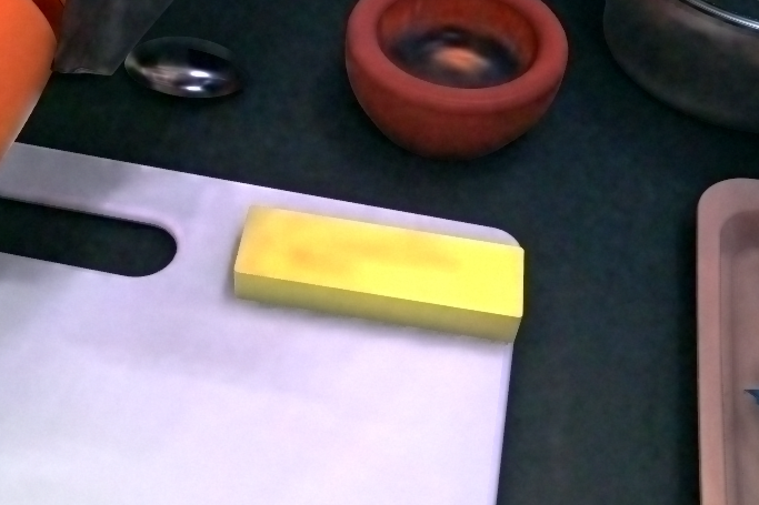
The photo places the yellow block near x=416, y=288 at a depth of 0.260 m.
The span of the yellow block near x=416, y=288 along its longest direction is 0.076 m.
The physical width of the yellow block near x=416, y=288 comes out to 0.027 m.
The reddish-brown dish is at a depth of 0.326 m.
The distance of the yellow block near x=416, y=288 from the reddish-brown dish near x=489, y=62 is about 0.105 m.
